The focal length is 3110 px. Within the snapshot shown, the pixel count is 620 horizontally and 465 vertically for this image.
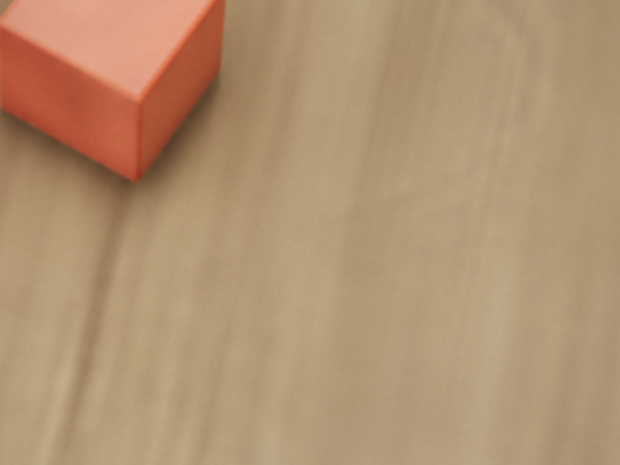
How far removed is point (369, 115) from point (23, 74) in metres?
0.06

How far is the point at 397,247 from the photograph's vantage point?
1.766ft

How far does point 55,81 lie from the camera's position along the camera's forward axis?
20.72 inches

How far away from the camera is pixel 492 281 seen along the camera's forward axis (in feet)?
1.76

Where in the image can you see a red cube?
(115, 89)

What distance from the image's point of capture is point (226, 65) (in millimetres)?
554

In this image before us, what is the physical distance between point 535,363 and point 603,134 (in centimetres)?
4.8

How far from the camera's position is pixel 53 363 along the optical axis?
523mm

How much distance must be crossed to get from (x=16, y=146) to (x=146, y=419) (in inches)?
2.25

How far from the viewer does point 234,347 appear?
0.53m

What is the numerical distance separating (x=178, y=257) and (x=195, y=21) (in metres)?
0.04

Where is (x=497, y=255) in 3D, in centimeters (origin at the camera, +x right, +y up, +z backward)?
(3.3, -0.4, -53.9)

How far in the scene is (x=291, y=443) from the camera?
519 millimetres

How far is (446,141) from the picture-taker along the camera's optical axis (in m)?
0.55

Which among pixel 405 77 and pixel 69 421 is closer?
pixel 69 421

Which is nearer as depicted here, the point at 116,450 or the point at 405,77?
the point at 116,450

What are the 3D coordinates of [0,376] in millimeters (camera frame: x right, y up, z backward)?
(-52, -24, -521)
